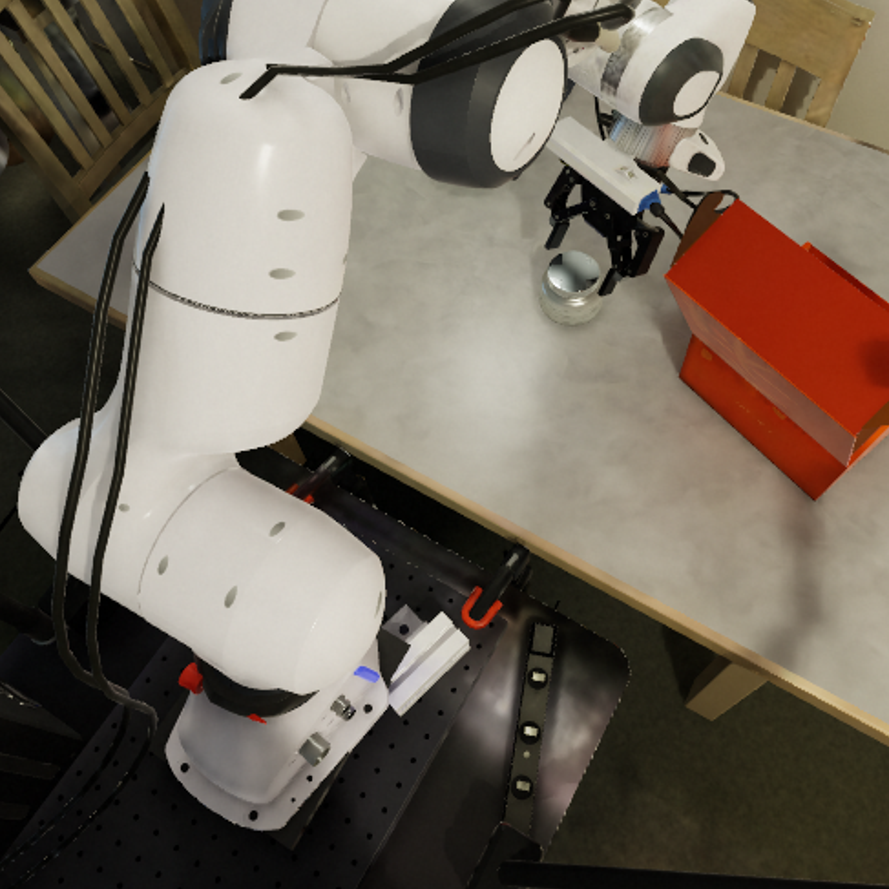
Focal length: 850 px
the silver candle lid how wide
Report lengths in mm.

63 millimeters

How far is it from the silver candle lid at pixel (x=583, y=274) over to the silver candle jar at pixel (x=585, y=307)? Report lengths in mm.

40 millimeters

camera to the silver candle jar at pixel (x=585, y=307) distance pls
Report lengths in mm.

1033 millimeters

